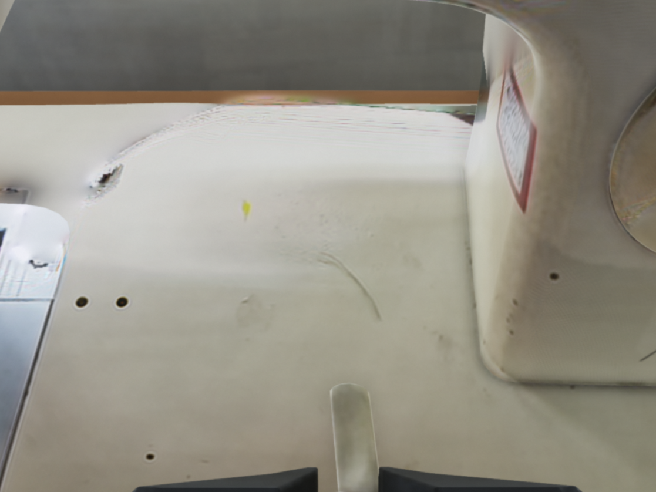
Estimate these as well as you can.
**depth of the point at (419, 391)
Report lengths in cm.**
approx. 24.8 cm

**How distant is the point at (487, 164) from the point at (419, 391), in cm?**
approx. 7.3 cm

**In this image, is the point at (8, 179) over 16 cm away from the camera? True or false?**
true

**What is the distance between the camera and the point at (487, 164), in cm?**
approx. 25.4 cm

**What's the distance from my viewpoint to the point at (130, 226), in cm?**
approx. 29.5 cm

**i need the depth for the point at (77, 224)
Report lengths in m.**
approx. 0.297 m

